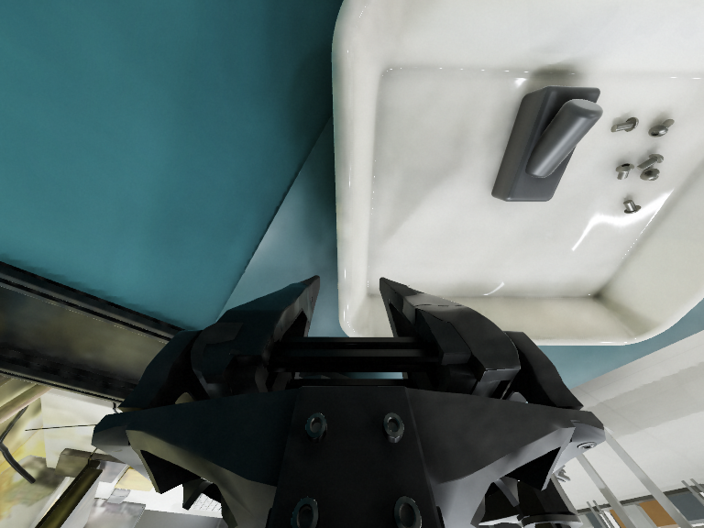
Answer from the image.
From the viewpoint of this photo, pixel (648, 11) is 9cm away.
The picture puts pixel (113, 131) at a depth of 14cm.
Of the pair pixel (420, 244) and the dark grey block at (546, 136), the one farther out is pixel (420, 244).
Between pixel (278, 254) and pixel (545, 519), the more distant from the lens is pixel (545, 519).
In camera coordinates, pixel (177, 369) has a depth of 8cm.
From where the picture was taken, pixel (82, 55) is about 12cm away.
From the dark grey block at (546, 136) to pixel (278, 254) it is 20cm.
